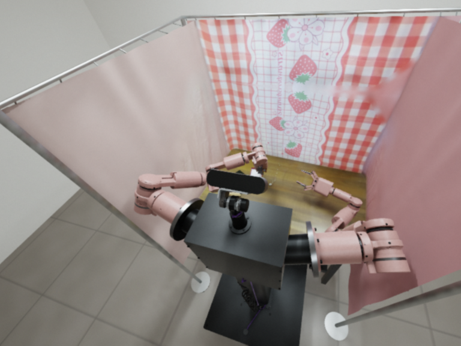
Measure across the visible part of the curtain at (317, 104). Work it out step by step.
True size ≈ 84.0 cm
Edges: (317, 17), (317, 164)
Apparent size = 164 - 17 = 147 px
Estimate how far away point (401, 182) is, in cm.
80.0
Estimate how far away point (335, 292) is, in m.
1.521
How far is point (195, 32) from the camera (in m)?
1.004
